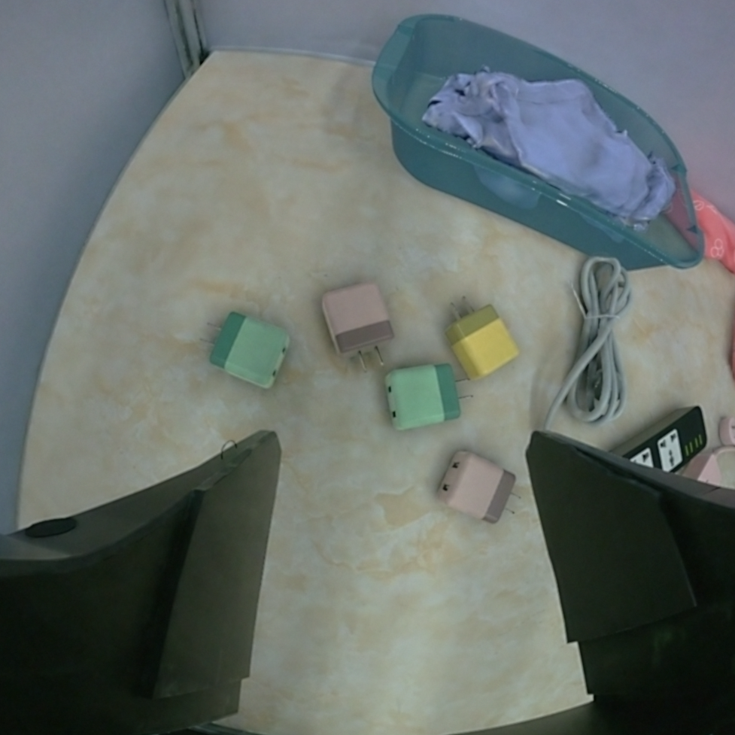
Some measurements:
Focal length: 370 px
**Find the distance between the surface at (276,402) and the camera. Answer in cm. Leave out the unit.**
26.8

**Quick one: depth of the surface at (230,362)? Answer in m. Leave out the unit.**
0.242

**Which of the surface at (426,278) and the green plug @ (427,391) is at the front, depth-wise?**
green plug @ (427,391)

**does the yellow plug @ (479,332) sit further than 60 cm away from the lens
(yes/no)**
no

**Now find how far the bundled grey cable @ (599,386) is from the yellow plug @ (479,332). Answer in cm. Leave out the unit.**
13.0

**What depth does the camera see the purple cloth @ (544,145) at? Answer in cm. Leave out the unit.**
26.4

